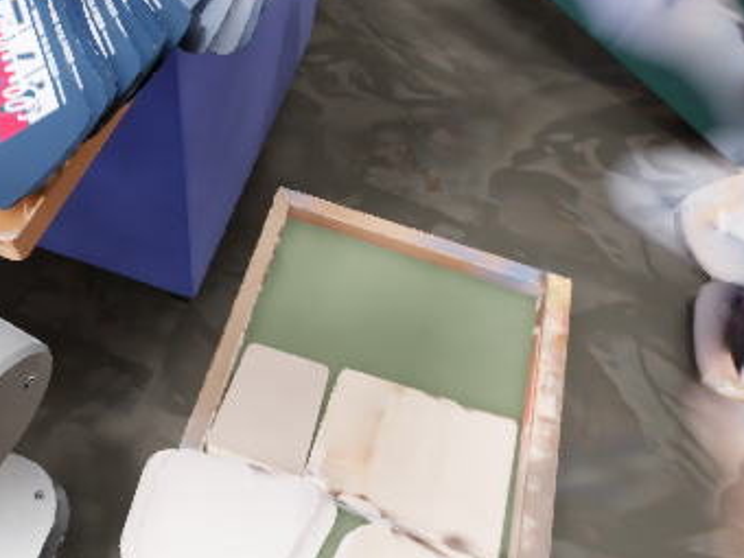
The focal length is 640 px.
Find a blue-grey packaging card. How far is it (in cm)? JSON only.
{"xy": [228, 42], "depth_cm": 49.7}
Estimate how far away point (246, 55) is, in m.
1.063
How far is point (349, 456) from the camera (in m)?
0.653
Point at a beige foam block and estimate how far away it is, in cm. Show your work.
Position in the image: (429, 482)
Endpoints: (319, 431), (507, 493)
Apparent size = √((507 − 319)² + (493 − 431)²) = 198 px
Physical size ≈ 20.1 cm
Depth = focal length × physical size ÷ apparent size = 640 × 20.1 ÷ 198 = 65.0 cm
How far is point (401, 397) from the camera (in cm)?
69.0
